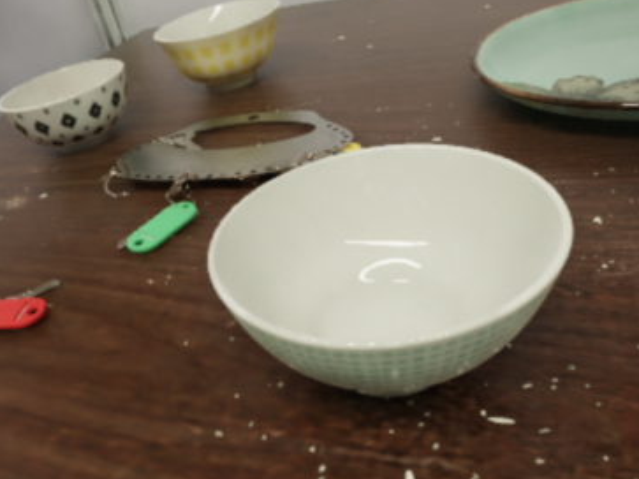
Camera-to-point (226, 199) range?
Answer: 33 cm, roughly.
Please determine how far apart the off-white bowl located at (365, 240) and the light blue plate located at (638, 37) are.
Answer: Roughly 29 cm in a straight line.
Find the distance between the off-white bowl located at (365, 240) and the camera.
Answer: About 23 cm from the camera.
What's the distance between the grey key holder plate located at (178, 171) and the white bowl located at (46, 115)?
Answer: ~13 cm
Quick one: the white bowl located at (46, 115) or point (271, 13), which is farther out from the camera?
Answer: Point (271, 13) is further.
Checking: how far is the grey key holder plate located at (178, 171) from my camera right now?
Answer: 36 cm from the camera.
